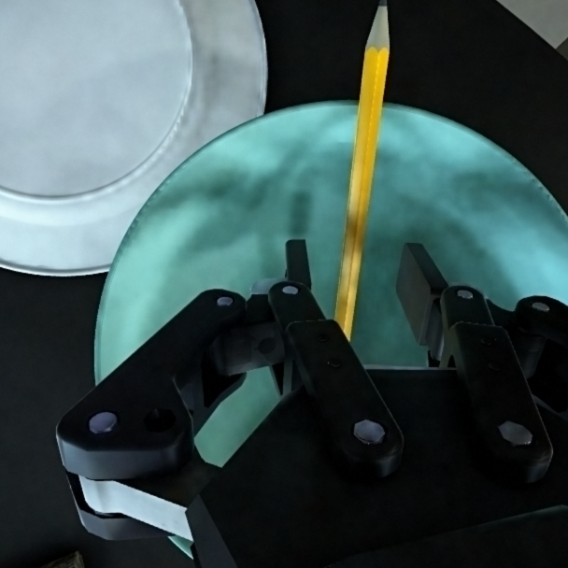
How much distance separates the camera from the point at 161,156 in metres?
0.204

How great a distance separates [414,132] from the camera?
16.1cm

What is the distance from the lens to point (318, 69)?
8.60 inches

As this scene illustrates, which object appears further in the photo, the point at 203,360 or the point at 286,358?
the point at 203,360

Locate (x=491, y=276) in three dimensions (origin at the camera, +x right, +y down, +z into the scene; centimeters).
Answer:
(9.1, -0.3, 19.5)

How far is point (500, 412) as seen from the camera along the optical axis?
0.267ft

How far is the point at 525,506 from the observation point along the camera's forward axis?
0.071 metres

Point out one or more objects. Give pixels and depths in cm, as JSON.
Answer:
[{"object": "yellow pencil", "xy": [378, 62], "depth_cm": 13.6}]

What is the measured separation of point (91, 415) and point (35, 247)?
6.09 inches

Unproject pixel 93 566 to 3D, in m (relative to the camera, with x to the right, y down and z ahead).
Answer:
(-0.091, 0.135, 0.214)

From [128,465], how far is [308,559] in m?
0.036

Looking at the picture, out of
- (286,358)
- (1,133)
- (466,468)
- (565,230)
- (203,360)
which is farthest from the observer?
(1,133)

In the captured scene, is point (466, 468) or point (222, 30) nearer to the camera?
point (466, 468)

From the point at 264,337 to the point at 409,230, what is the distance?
11.1 centimetres

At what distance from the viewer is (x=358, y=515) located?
0.227 feet

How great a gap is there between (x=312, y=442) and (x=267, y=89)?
184 mm

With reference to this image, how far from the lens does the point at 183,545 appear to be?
0.146m

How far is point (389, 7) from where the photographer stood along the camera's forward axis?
219 mm
